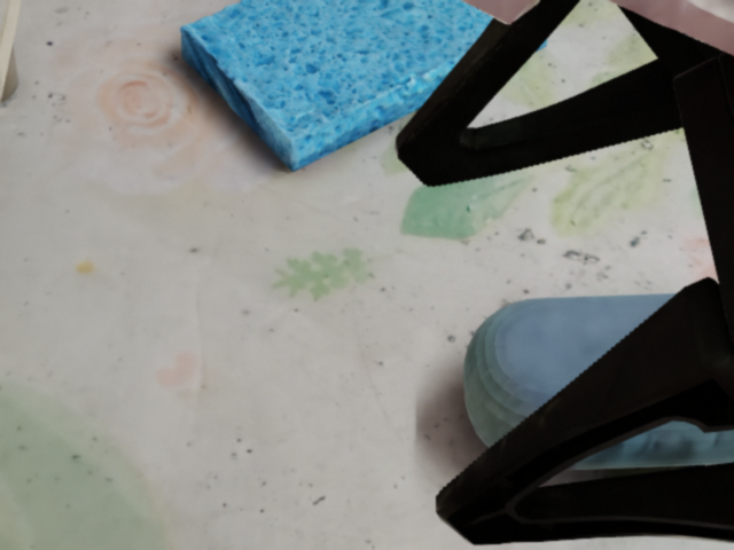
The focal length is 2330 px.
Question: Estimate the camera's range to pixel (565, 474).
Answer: 760 mm

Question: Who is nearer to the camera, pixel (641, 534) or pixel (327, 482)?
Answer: Pixel (641, 534)

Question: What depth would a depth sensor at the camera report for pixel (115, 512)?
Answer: 748 mm

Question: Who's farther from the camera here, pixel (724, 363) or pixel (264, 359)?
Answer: Pixel (264, 359)

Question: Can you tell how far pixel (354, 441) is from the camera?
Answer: 769 mm

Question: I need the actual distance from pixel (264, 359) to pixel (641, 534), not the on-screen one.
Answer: 367 mm

